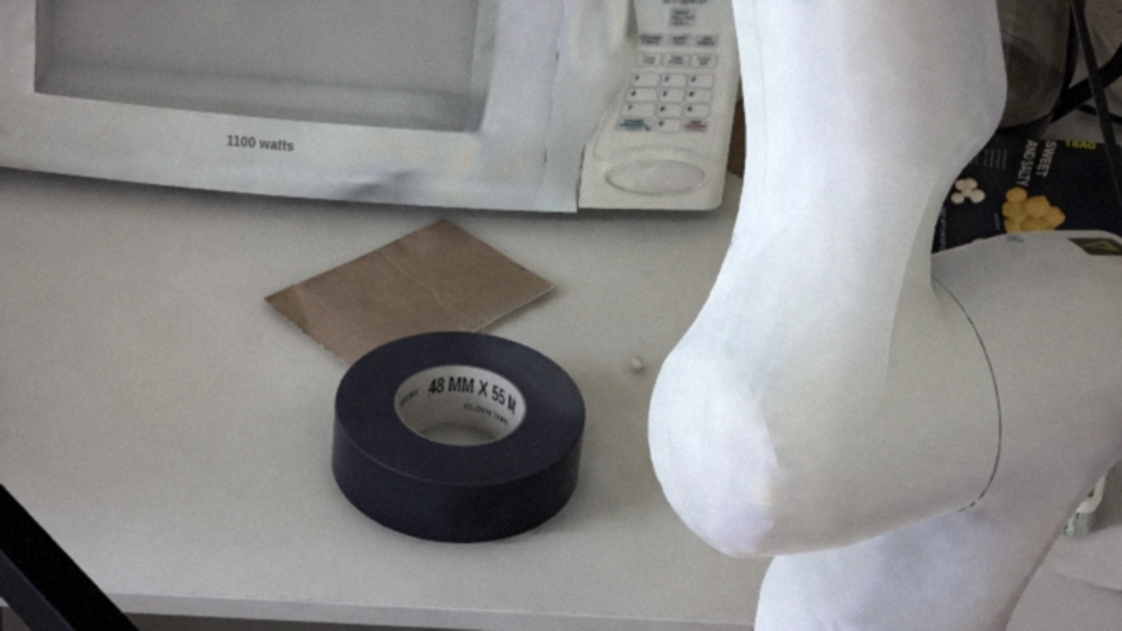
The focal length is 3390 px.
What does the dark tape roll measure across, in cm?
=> 15 cm
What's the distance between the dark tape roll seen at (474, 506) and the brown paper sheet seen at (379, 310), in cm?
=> 24 cm
